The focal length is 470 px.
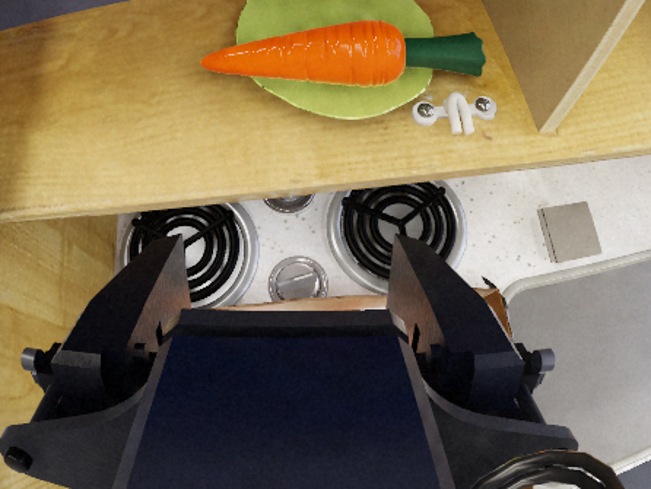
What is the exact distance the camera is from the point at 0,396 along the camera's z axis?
218mm

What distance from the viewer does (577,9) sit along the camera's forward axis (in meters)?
0.147

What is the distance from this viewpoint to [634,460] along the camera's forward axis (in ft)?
1.197

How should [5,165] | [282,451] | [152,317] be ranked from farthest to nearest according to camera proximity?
1. [5,165]
2. [152,317]
3. [282,451]

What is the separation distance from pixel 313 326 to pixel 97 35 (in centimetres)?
24.1

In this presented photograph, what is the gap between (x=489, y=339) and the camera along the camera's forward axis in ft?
0.267

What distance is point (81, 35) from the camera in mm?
218

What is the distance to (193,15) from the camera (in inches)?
8.71

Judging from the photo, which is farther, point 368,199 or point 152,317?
point 368,199

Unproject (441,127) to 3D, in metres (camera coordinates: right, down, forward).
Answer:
(0.053, -0.051, 0.201)

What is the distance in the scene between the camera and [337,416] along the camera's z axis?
4.0 centimetres

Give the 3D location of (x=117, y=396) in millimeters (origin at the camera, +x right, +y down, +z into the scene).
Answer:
(-39, 31, 81)

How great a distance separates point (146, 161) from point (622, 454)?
0.487 metres

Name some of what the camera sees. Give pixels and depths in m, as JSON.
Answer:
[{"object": "orange toy carrot", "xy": [372, 63], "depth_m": 0.179}]

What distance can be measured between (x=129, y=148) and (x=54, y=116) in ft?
0.169

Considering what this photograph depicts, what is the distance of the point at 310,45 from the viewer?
0.586 feet

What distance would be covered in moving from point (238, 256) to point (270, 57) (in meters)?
0.271

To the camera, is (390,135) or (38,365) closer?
(38,365)
